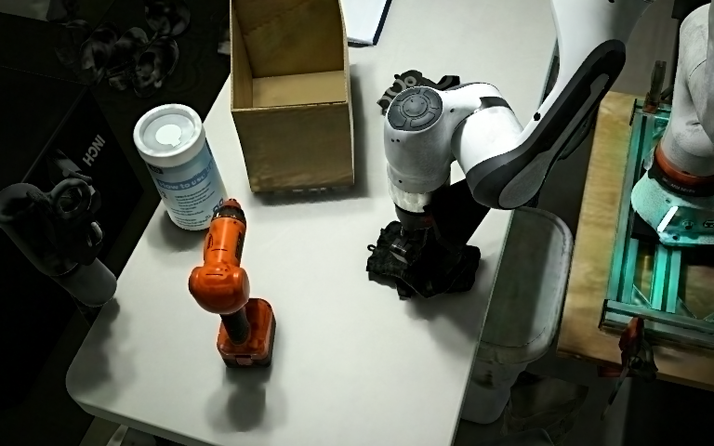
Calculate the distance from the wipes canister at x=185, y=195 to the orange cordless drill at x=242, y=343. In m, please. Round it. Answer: 0.3
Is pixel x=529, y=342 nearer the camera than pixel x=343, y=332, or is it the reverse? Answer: pixel x=343, y=332
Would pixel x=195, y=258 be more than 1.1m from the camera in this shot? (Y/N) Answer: Y
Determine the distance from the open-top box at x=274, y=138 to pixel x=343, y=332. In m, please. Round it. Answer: 0.3
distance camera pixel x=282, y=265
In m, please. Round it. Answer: 1.3
